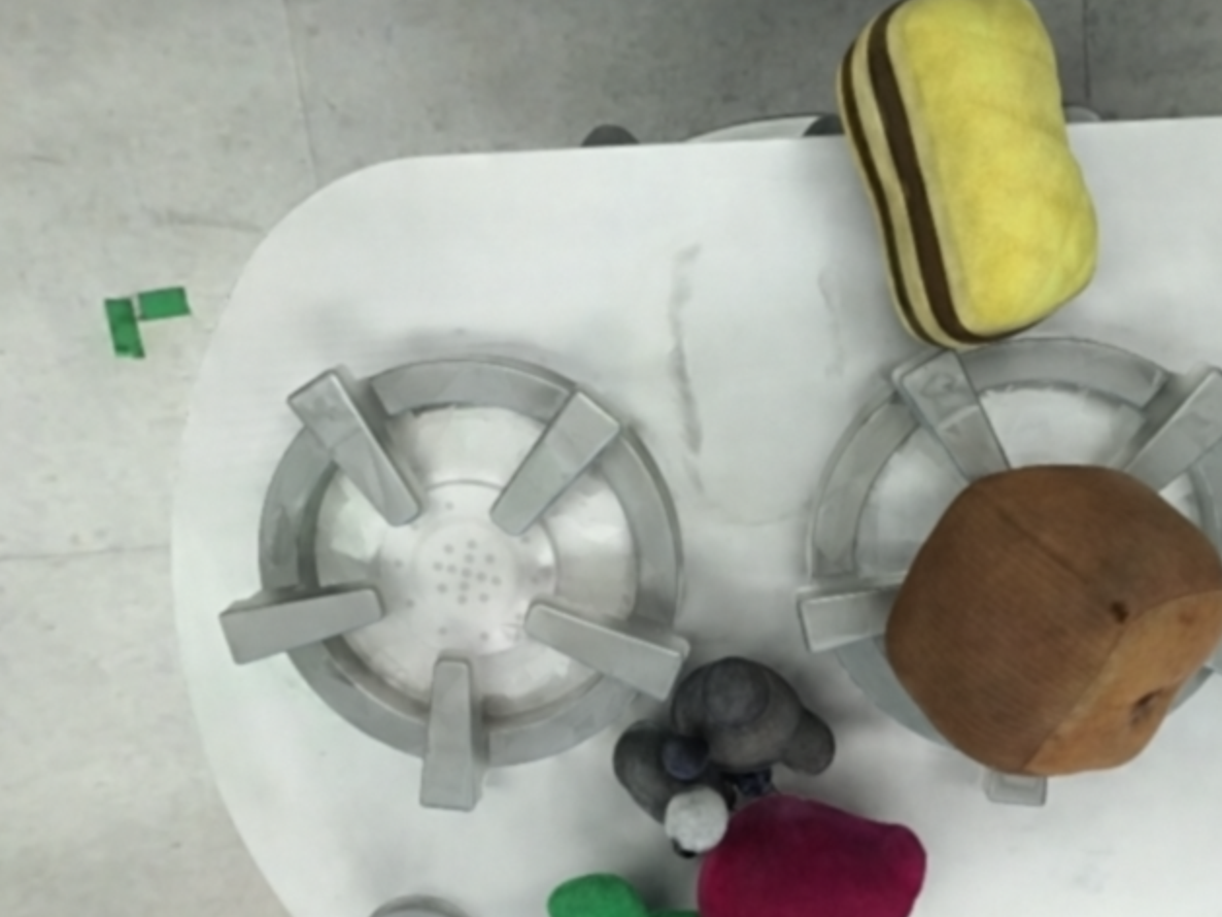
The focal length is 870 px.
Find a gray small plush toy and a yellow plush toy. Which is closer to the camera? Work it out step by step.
Gray small plush toy: pixel (750, 725), depth ≈ 25.1 cm
Yellow plush toy: pixel (991, 193), depth ≈ 20.0 cm
Comparison: 20.0 < 25.1
Answer: yellow plush toy
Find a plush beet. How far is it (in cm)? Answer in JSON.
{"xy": [762, 884], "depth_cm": 24.6}
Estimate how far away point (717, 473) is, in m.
0.270
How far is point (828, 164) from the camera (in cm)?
25.2
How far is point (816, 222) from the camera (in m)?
0.255
